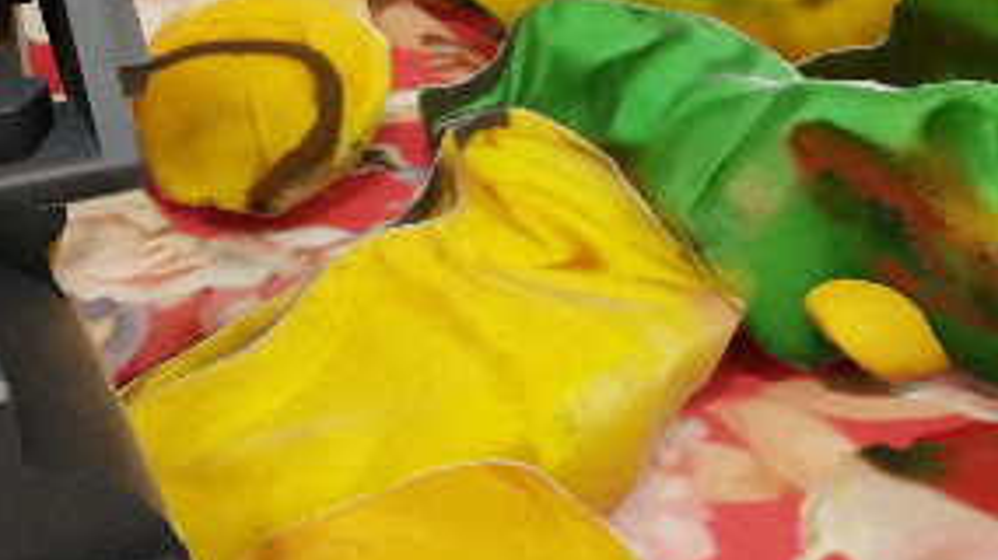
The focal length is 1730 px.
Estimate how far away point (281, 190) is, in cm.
62.4
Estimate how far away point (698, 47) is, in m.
0.631
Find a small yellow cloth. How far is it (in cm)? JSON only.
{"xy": [246, 92], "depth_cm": 65.4}
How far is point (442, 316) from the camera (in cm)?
52.9
